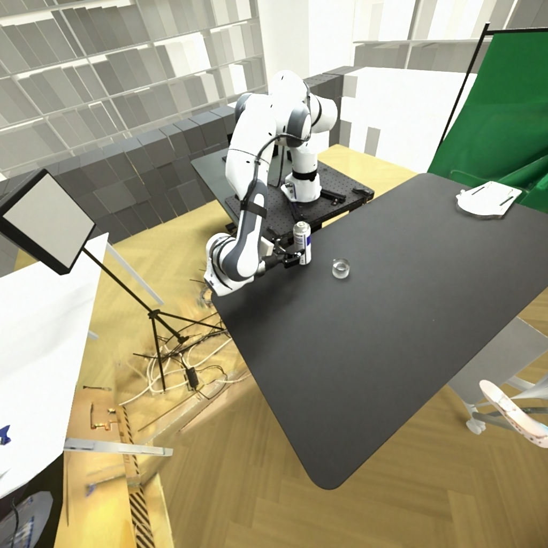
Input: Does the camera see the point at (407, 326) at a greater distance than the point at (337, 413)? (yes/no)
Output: yes
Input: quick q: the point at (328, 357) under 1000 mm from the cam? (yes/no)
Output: yes
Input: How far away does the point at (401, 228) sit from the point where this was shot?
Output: about 964 mm
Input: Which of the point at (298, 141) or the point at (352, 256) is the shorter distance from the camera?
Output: the point at (298, 141)
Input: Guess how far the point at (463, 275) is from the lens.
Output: about 780 mm
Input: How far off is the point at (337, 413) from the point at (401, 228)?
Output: about 773 mm
